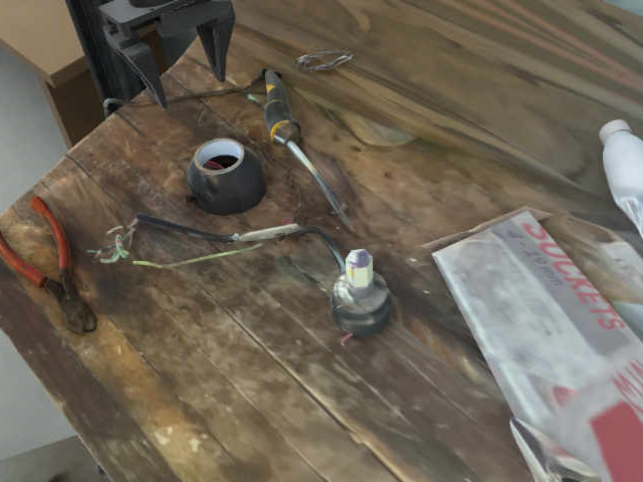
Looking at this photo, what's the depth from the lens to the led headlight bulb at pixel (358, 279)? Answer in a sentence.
Looking through the camera, the led headlight bulb at pixel (358, 279) is about 0.693 m away.

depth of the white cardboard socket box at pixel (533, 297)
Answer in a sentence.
Seen from the camera, the white cardboard socket box at pixel (533, 297) lies at a depth of 0.720 m.

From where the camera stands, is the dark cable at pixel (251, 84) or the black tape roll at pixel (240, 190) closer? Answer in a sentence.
Comparing the dark cable at pixel (251, 84) with the black tape roll at pixel (240, 190), the nearer to the camera is the black tape roll.

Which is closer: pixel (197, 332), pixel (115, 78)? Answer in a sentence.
For pixel (197, 332) versus pixel (115, 78), closer to the camera is pixel (197, 332).

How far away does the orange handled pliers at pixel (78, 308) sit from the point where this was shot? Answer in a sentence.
Along the camera's viewing axis, the orange handled pliers at pixel (78, 308) are 0.761 m out.

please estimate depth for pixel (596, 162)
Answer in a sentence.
Pixel (596, 162) lies at roughly 0.847 m from the camera.

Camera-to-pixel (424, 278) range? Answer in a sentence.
From the lens, pixel (424, 278) is about 0.765 m away.

